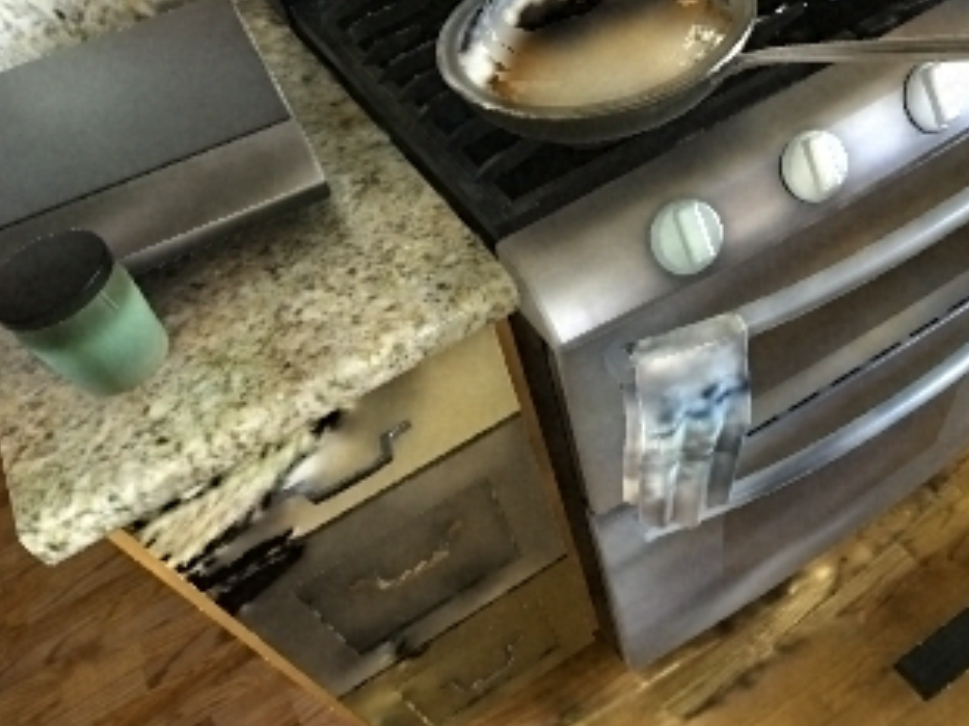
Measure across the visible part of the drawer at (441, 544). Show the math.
True span ≈ 32.9 cm
Endpoints: (268, 646), (544, 485)
Span in pixels = sqrt((544 - 268)^2 + (646 - 485)^2) = 320 px
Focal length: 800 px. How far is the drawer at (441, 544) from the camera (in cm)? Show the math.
Distance from the camera = focal length * true span / span in pixels = 800 * 32.9 / 320 = 82.2 cm
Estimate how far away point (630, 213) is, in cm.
62.9
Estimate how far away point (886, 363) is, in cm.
95.7
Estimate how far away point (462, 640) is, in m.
1.026
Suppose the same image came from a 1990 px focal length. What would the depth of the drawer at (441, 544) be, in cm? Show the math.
Distance from the camera = focal length * true span / span in pixels = 1990 * 32.9 / 320 = 204.6 cm
